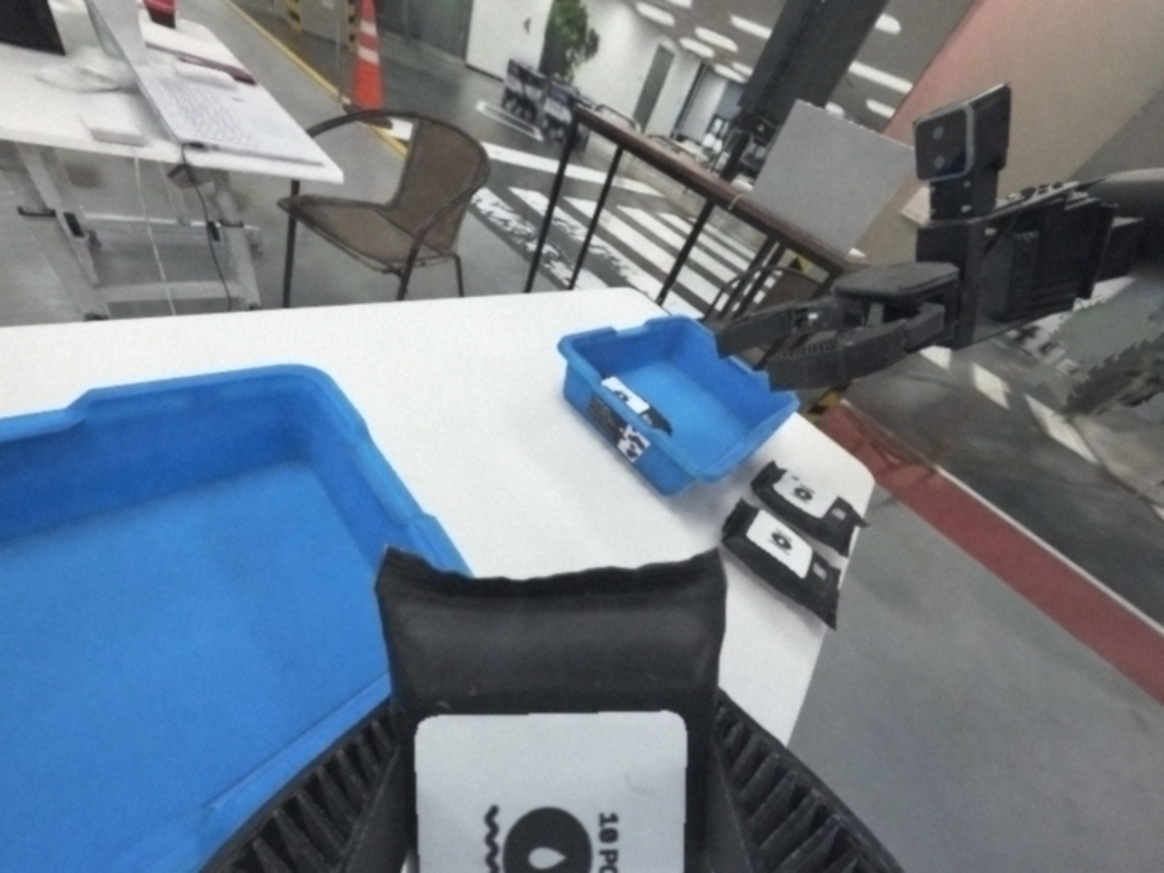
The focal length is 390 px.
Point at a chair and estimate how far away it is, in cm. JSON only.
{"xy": [408, 240], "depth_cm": 142.1}
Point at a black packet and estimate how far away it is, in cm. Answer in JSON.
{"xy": [778, 566], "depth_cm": 38.3}
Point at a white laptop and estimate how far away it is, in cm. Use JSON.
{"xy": [234, 132], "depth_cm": 77.9}
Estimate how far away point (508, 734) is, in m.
0.077
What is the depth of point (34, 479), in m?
0.212
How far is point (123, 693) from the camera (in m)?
0.195
